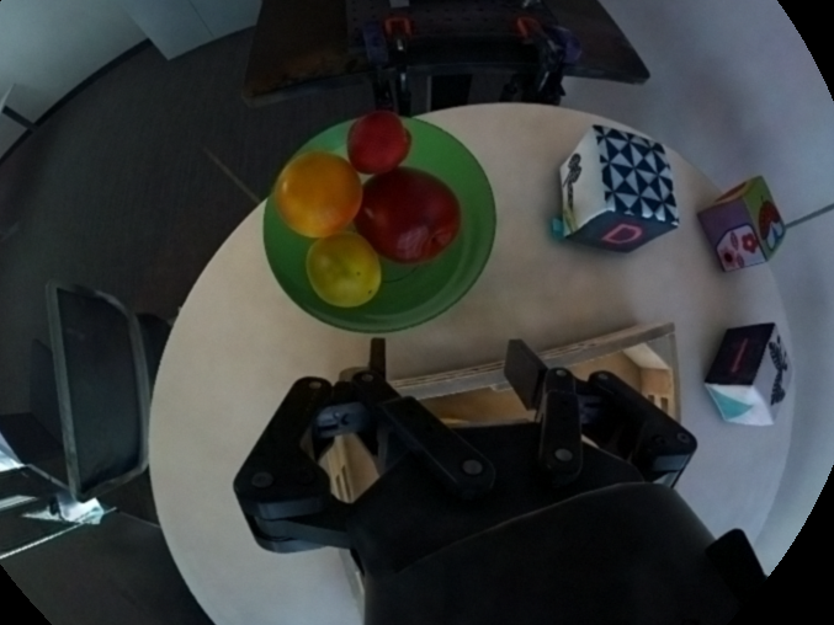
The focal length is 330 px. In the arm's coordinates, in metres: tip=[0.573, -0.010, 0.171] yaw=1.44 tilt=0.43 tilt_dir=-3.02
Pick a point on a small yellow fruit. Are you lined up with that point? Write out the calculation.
Small yellow fruit: pixel (338, 254)
Where the gripper would land: (435, 347)
Offset right in the picture: about -0.066 m
Offset up in the picture: about 0.061 m
Picture right, in the arm's axes = (cos(yaw), sin(yaw)) = (cos(1.44), sin(1.44)) = (0.130, 0.991)
Picture up, in the arm's axes = (-sin(yaw), cos(yaw)) = (-0.991, 0.130)
Move = offset right * picture right + offset up * picture up = -0.066 * (0.130, 0.991) + 0.061 * (-0.991, 0.130) = (-0.069, -0.057) m
New position = tip + move = (0.573, -0.010) + (-0.069, -0.057) = (0.504, -0.067) m
Length of the move = sqrt((-0.069)^2 + (-0.057)^2) = 0.089 m
Lined up (within 0.02 m)? 0.089 >= 0.02, so no
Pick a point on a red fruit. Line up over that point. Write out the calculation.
Red fruit: pixel (373, 143)
Where the gripper would land: (435, 347)
Offset right in the picture: about -0.042 m
Offset up in the picture: about 0.128 m
Picture right, in the arm's axes = (cos(yaw), sin(yaw)) = (cos(1.44), sin(1.44)) = (0.130, 0.991)
Picture up, in the arm's axes = (-sin(yaw), cos(yaw)) = (-0.991, 0.130)
Move = offset right * picture right + offset up * picture up = -0.042 * (0.130, 0.991) + 0.128 * (-0.991, 0.130) = (-0.132, -0.025) m
New position = tip + move = (0.573, -0.010) + (-0.132, -0.025) = (0.441, -0.035) m
Length of the move = sqrt((-0.132)^2 + (-0.025)^2) = 0.134 m
Lined up before the move (within 0.02 m)? 0.134 >= 0.02, so no
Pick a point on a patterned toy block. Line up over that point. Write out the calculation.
Patterned toy block: pixel (620, 166)
Where the gripper would land: (435, 347)
Offset right in the picture: about 0.142 m
Offset up in the picture: about 0.131 m
Picture right, in the arm's axes = (cos(yaw), sin(yaw)) = (cos(1.44), sin(1.44)) = (0.130, 0.991)
Picture up, in the arm's axes = (-sin(yaw), cos(yaw)) = (-0.991, 0.130)
Move = offset right * picture right + offset up * picture up = 0.142 * (0.130, 0.991) + 0.131 * (-0.991, 0.130) = (-0.111, 0.158) m
New position = tip + move = (0.573, -0.010) + (-0.111, 0.158) = (0.462, 0.148) m
Length of the move = sqrt((-0.111)^2 + 0.158^2) = 0.193 m
Lined up before the move (within 0.02 m)? 0.193 >= 0.02, so no
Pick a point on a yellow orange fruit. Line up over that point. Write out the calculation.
Yellow orange fruit: pixel (320, 182)
Where the gripper would land: (435, 347)
Offset right in the picture: about -0.073 m
Offset up in the picture: about 0.099 m
Picture right, in the arm's axes = (cos(yaw), sin(yaw)) = (cos(1.44), sin(1.44)) = (0.130, 0.991)
Picture up, in the arm's axes = (-sin(yaw), cos(yaw)) = (-0.991, 0.130)
Move = offset right * picture right + offset up * picture up = -0.073 * (0.130, 0.991) + 0.099 * (-0.991, 0.130) = (-0.108, -0.059) m
New position = tip + move = (0.573, -0.010) + (-0.108, -0.059) = (0.465, -0.069) m
Length of the move = sqrt((-0.108)^2 + (-0.059)^2) = 0.123 m
Lined up before the move (within 0.02 m)? 0.123 >= 0.02, so no
